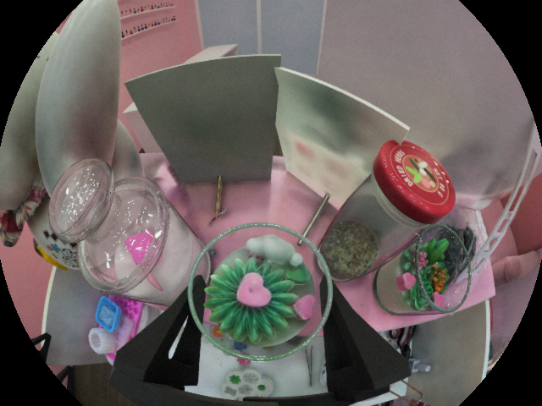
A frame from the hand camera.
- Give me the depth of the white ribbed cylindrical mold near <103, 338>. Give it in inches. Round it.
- Its depth is about 9 inches.
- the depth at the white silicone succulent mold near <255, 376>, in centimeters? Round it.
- It's 31 centimeters away.
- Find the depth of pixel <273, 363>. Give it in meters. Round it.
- Maybe 0.34 meters.
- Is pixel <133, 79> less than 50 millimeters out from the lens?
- No
